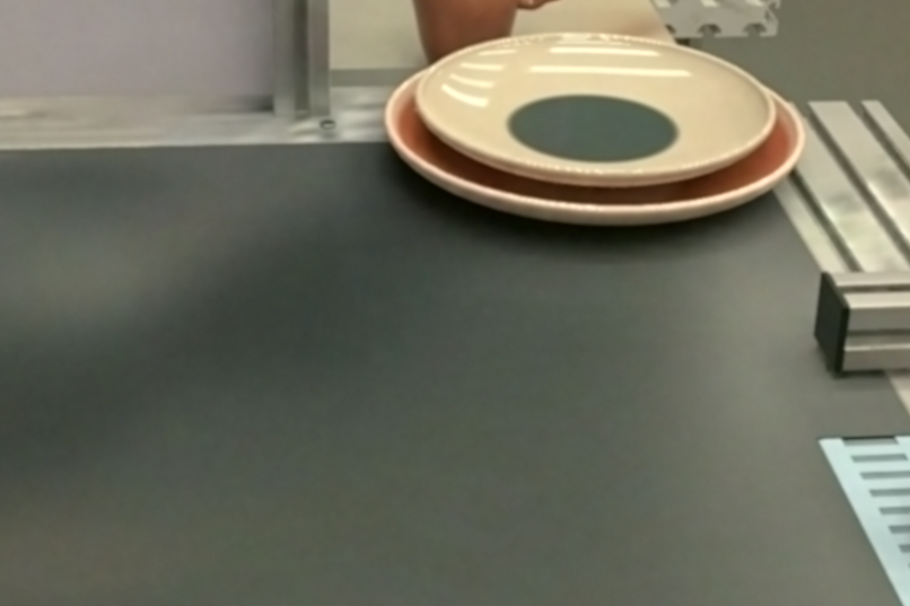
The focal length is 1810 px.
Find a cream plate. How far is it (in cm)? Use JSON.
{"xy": [623, 134], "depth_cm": 90.0}
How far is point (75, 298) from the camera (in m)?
0.776
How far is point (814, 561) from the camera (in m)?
0.620
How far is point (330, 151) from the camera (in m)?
0.920
